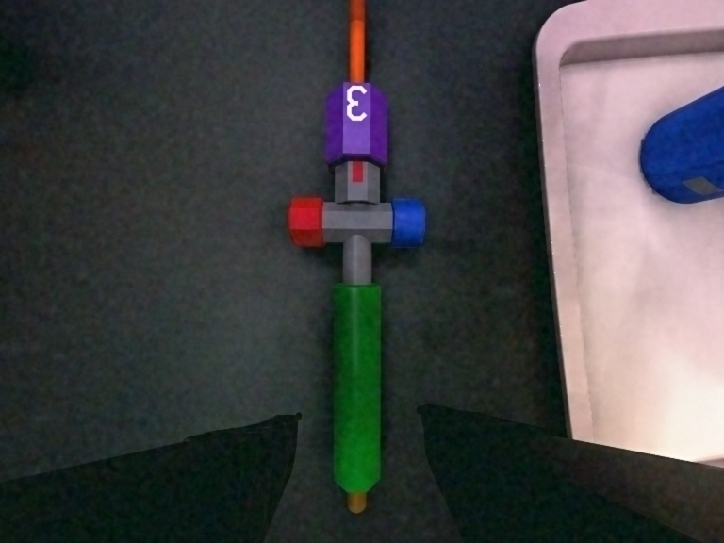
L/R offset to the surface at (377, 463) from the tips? 0.3 inches right.
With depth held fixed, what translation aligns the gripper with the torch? 0.1 inches left, 0.9 inches up.
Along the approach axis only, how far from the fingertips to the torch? Approx. 0.8 inches.
